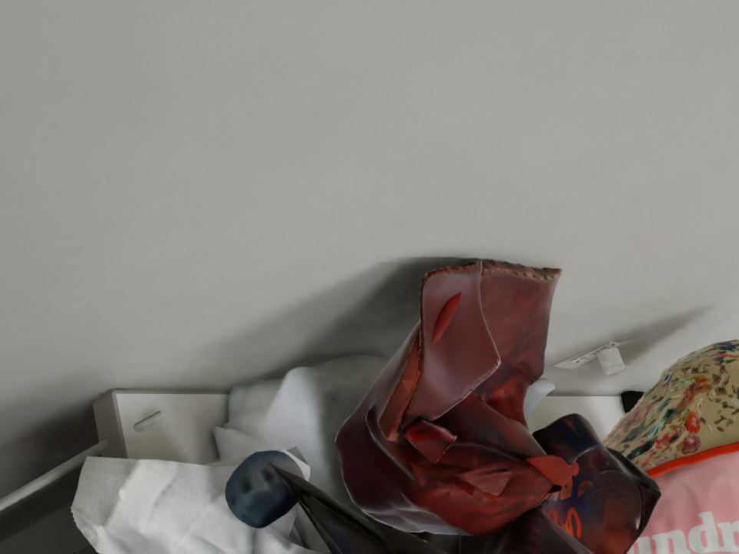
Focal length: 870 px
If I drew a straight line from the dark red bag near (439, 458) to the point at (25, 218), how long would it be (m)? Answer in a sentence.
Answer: My estimate is 0.367 meters.
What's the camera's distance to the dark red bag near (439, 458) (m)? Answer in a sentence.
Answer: Its depth is about 0.683 meters.
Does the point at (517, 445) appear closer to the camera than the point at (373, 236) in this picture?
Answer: No
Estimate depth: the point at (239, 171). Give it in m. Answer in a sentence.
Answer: The point at (239, 171) sits about 0.480 meters away.
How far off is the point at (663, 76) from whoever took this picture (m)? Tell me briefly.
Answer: Maybe 0.517 meters.
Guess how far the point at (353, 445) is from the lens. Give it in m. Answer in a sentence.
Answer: It's about 0.756 meters away.
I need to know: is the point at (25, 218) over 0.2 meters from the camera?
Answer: Yes
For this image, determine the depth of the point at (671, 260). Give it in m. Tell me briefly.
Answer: Roughly 0.893 meters from the viewpoint.
